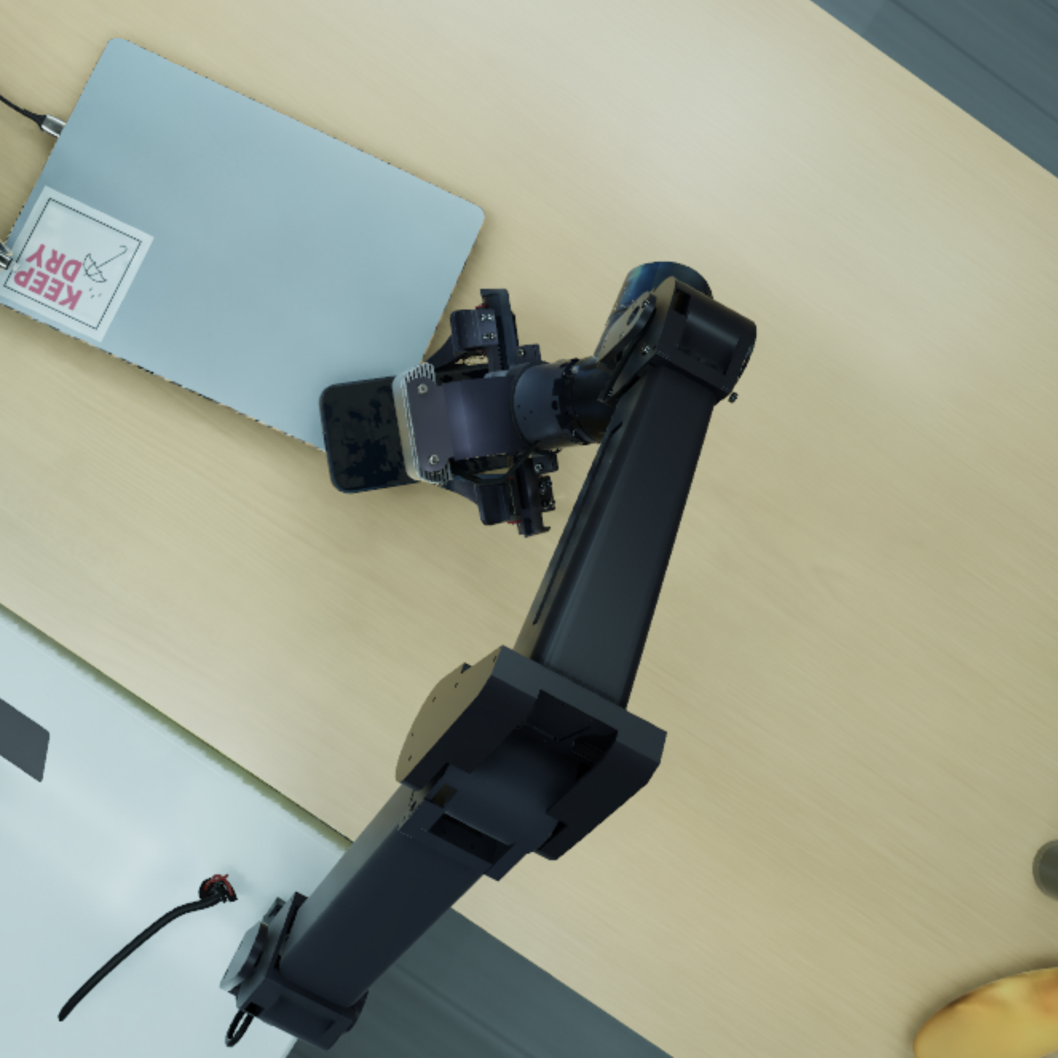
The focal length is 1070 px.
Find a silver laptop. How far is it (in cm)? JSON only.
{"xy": [147, 249], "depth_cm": 81.1}
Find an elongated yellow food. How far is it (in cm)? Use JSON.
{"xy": [1049, 1014], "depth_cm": 81.3}
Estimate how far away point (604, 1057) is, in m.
1.540
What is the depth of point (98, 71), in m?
0.820
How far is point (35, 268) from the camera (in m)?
0.801
